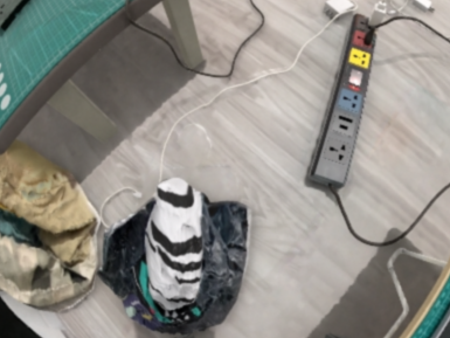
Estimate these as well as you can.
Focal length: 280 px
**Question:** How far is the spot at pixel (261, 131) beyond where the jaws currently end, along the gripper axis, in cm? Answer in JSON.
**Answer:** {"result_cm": 42.1}

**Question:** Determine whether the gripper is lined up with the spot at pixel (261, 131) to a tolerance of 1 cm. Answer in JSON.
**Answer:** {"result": false}

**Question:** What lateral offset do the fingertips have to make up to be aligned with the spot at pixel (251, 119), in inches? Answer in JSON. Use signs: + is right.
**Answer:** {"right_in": -0.5}

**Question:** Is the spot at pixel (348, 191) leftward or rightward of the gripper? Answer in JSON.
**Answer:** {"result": "right"}

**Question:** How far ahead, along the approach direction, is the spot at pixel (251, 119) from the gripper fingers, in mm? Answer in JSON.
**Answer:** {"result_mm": 433}

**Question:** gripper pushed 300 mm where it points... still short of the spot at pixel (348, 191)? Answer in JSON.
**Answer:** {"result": true}

